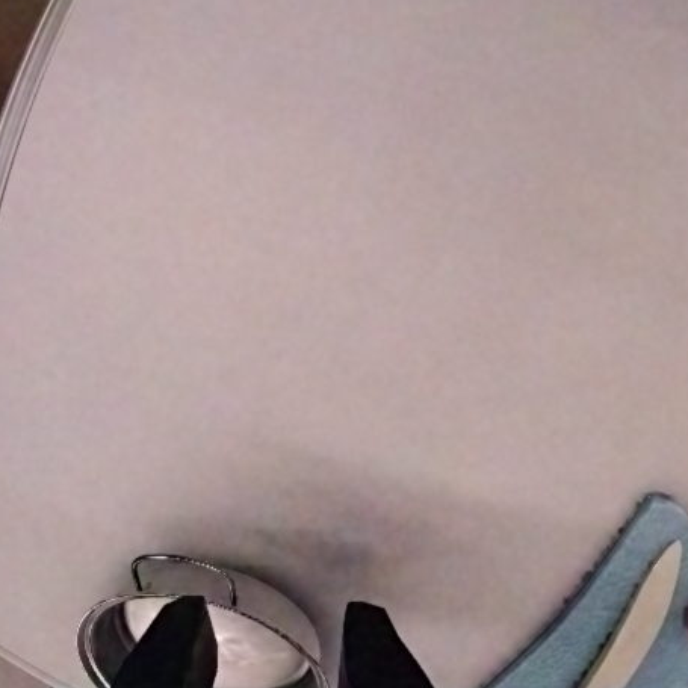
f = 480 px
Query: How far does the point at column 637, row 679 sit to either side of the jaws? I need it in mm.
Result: Right by 171 mm.
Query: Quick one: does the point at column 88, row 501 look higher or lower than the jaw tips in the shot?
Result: Higher.
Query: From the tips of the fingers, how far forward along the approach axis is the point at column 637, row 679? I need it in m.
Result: 0.019 m.
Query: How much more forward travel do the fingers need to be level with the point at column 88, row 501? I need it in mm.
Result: 51 mm.
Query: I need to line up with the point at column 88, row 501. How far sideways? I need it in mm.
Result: Left by 75 mm.
